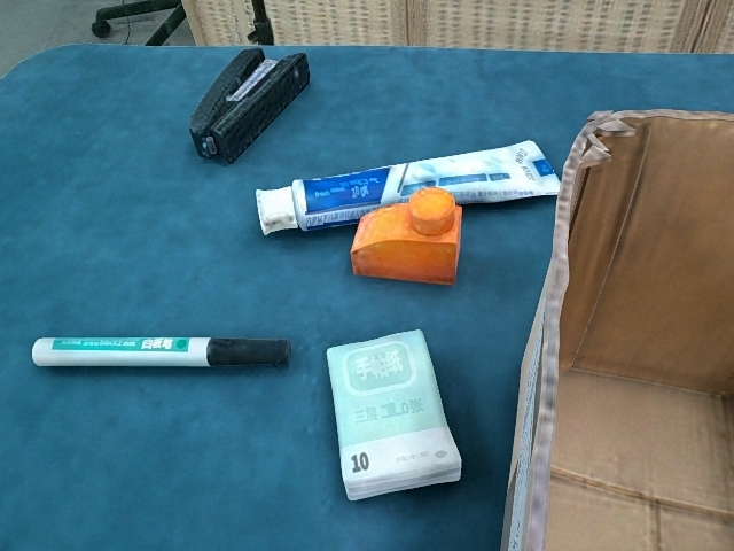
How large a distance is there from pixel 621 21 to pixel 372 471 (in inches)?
42.51

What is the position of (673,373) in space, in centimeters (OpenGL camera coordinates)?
(15.0, -4.8, -30.2)

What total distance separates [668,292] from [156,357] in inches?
10.18

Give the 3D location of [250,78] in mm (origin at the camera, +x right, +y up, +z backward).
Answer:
(-94, 159, -499)

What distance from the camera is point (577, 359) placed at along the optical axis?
315 millimetres

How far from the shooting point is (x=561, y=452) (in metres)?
0.29

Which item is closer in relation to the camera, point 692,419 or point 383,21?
point 692,419

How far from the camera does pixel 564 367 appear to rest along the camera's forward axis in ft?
1.04

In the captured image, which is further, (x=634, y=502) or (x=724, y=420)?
(x=724, y=420)

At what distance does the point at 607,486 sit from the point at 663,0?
1030 millimetres

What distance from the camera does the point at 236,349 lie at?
1.102 ft

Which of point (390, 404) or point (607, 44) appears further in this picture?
point (607, 44)

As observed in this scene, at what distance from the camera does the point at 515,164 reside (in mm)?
422

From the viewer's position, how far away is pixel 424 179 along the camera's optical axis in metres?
0.40

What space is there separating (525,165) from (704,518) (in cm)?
24.0

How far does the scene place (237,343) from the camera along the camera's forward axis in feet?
1.11

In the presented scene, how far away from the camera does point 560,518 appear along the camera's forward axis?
272 millimetres
